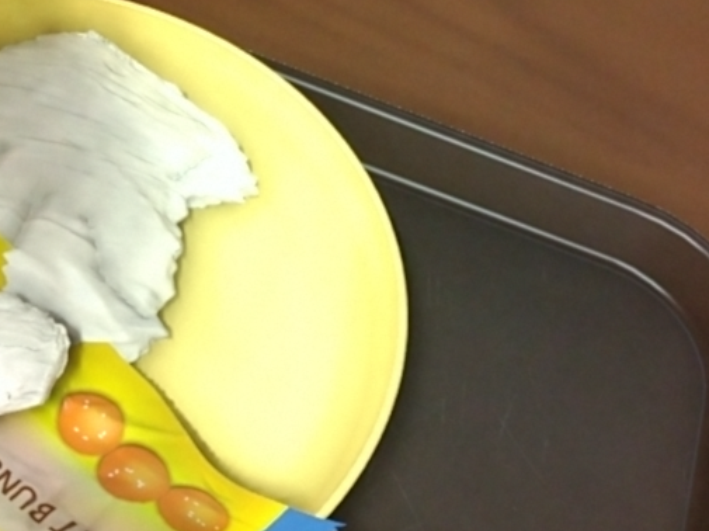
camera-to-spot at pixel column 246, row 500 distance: 0.30 m.
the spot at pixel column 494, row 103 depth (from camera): 0.42 m.
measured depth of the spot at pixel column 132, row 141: 0.36 m.
